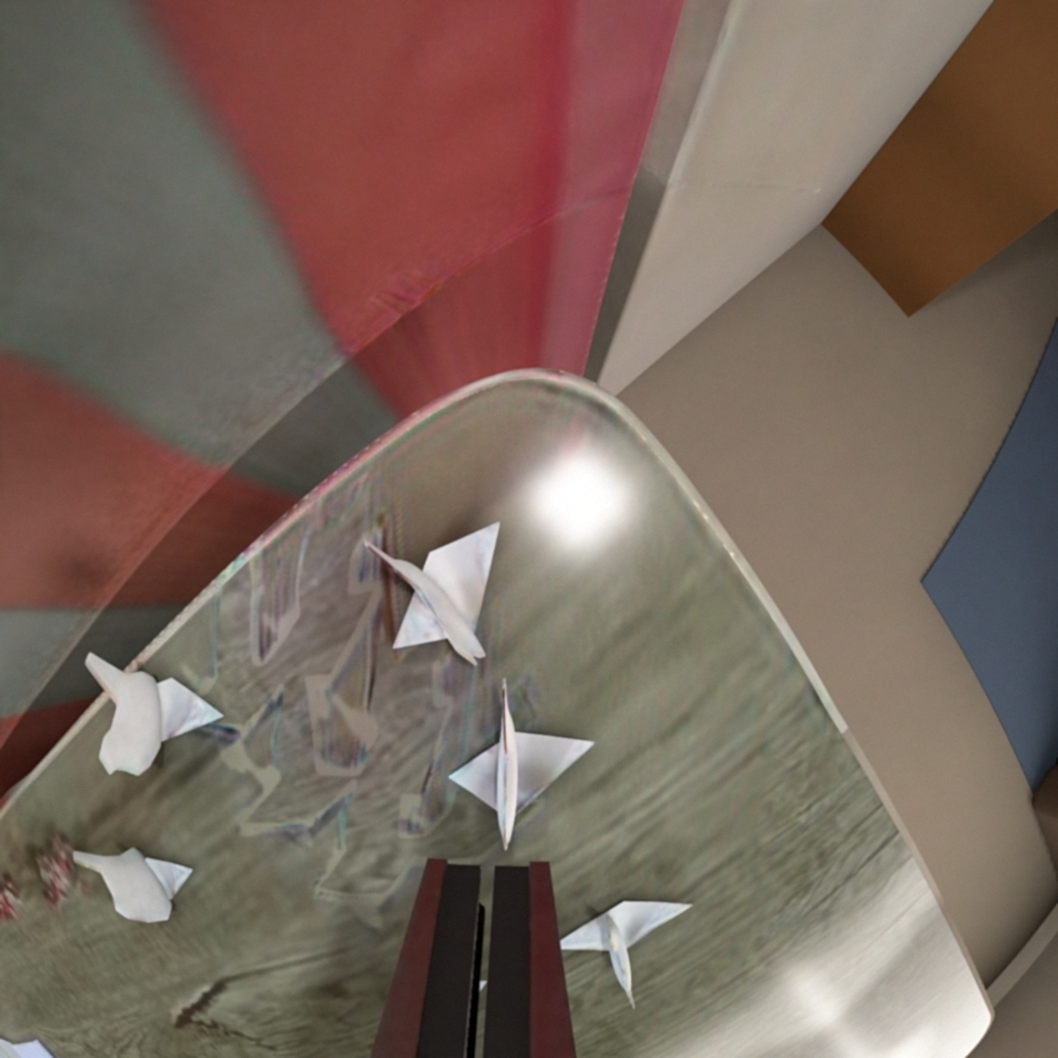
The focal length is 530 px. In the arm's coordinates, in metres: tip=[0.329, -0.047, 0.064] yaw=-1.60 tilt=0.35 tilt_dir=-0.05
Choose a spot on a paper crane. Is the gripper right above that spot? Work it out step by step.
Paper crane: pixel (508, 779)
Spot straight below the gripper: (498, 816)
Error right in the picture ~ 0.004 m
Error up in the picture ~ 0.013 m
Picture right, in the arm's axes = (cos(yaw), sin(yaw)) = (cos(-1.60), sin(-1.60)) = (-0.029, -1.000)
Picture up, in the arm's axes = (-sin(yaw), cos(yaw)) = (1.000, -0.029)
Move = error right * picture right + error up * picture up = 0.004 * (-0.029, -1.000) + 0.013 * (1.000, -0.029) = (0.013, -0.004) m
Goal = tip + move = (0.329, -0.047) + (0.013, -0.004) = (0.342, -0.051) m
Distance to move = sqrt(0.013**2 + (-0.004)**2) = 0.014 m
Lined up (within 0.02 m)? 0.014 < 0.02, so yes
